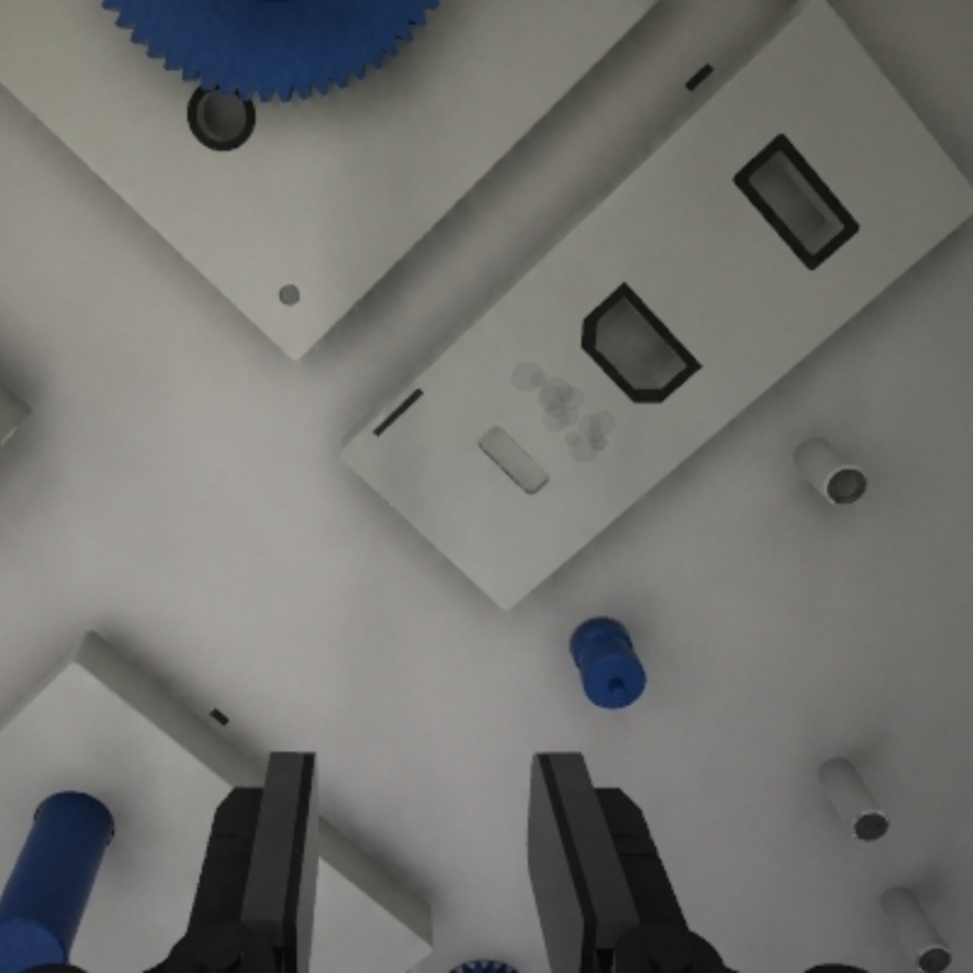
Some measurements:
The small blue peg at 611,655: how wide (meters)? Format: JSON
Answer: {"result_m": 0.011}
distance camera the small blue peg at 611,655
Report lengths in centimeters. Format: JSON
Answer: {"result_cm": 21.4}
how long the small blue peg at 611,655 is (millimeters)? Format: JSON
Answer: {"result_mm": 19}
